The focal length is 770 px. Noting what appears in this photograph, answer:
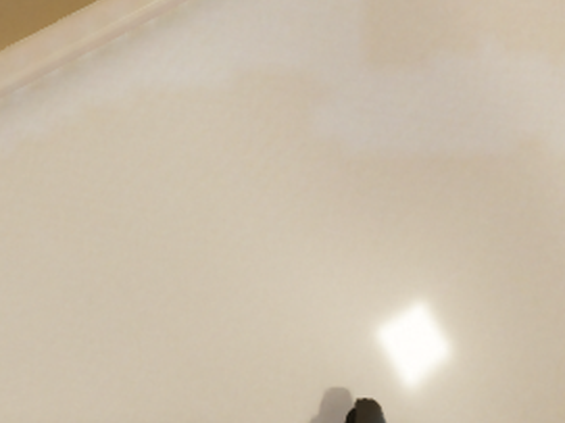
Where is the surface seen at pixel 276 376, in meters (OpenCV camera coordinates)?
(-0.001, 0.027, 0.125)

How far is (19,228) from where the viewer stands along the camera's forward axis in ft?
0.424

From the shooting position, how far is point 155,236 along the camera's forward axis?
128 mm

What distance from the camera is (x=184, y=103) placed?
130mm

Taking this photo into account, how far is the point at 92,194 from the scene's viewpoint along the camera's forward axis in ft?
0.424

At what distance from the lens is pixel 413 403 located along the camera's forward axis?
12.3 cm

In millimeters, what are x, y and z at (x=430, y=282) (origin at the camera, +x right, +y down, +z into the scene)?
(25, 12, 125)

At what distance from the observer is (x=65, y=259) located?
12.8 centimetres

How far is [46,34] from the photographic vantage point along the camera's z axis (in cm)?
13.0

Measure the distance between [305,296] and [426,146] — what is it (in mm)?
32

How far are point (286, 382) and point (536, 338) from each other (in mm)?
42

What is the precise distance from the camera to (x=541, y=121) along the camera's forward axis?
0.127 metres

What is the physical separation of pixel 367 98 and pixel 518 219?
0.032 metres

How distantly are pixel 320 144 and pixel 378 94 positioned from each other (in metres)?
0.013

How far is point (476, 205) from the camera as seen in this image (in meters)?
0.126

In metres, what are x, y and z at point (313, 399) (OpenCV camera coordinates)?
(0.005, 0.031, 0.124)

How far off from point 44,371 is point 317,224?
0.165 feet
